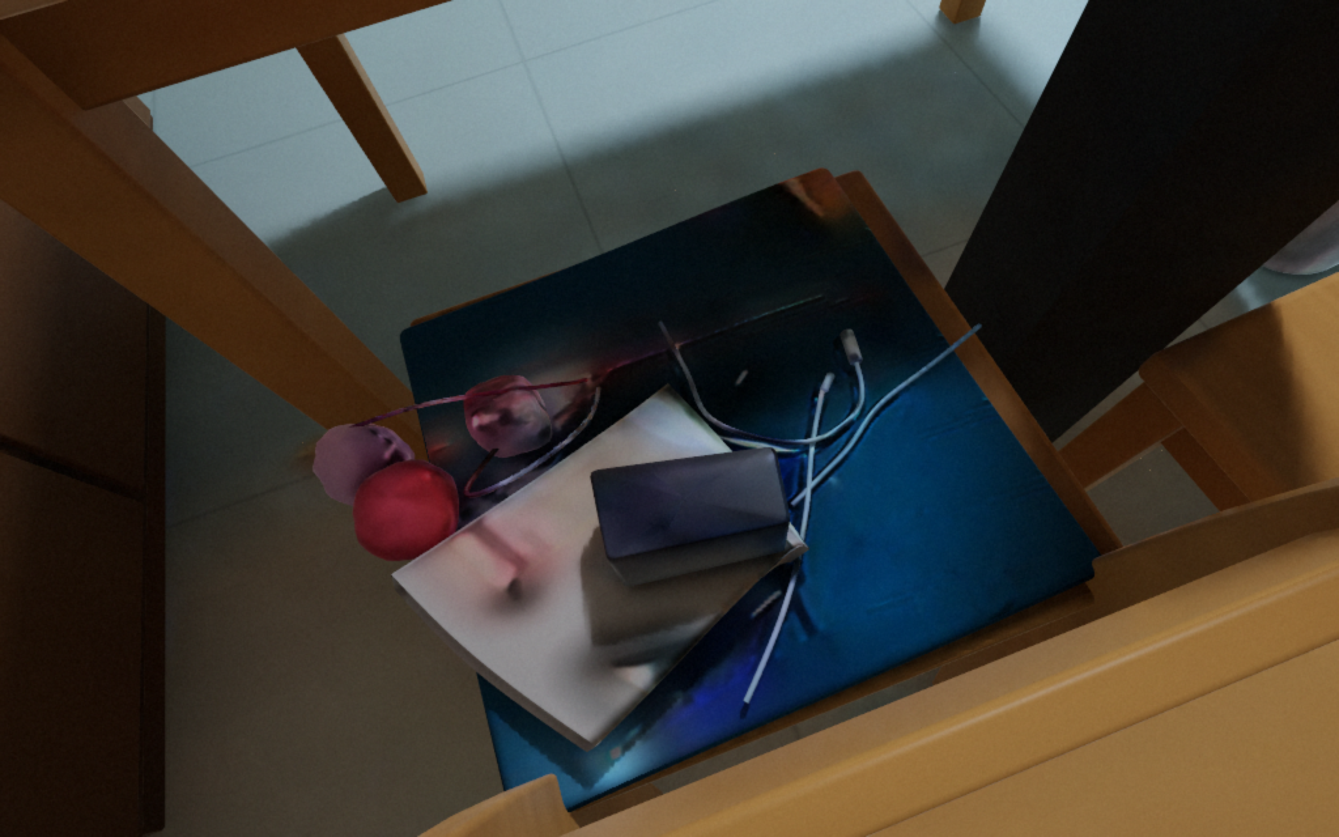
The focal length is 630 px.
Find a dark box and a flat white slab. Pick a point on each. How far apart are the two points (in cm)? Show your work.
Dark box: pixel (650, 508), depth: about 34.2 cm
Flat white slab: pixel (488, 599), depth: about 38.5 cm
Offset across the image: about 11.9 cm
Depth offset = 38.5 - 34.2 = 4.3 cm
Distance = sqrt(offset across the image^2 + depth offset^2) = sqrt(11.9^2 + 4.3^2) = 12.7 cm
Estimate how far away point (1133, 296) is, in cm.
49.0
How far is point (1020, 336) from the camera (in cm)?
54.7
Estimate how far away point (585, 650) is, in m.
0.366
